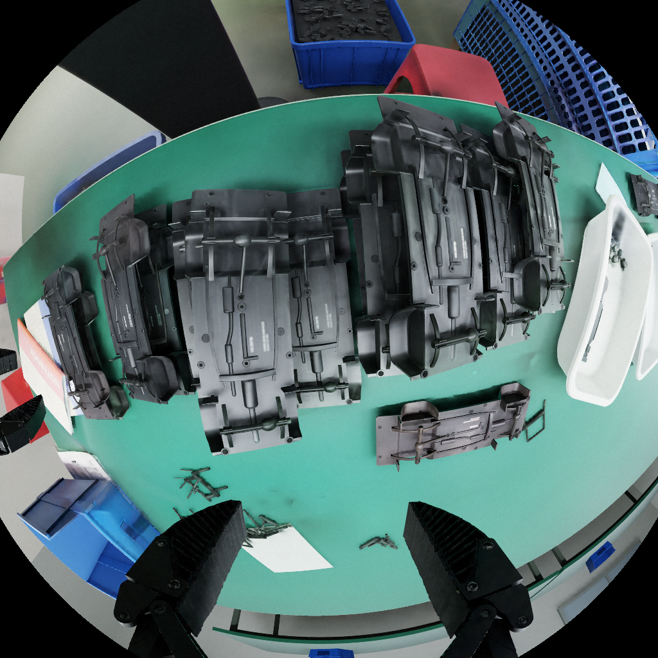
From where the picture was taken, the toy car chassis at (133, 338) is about 19.3 cm away.
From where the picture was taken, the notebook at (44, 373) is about 24.3 cm away.
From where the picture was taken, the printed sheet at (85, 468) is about 31.2 cm away.
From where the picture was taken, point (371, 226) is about 17.3 cm away.
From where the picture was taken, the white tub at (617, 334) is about 23.1 cm away.
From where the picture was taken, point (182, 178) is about 20.7 cm away.
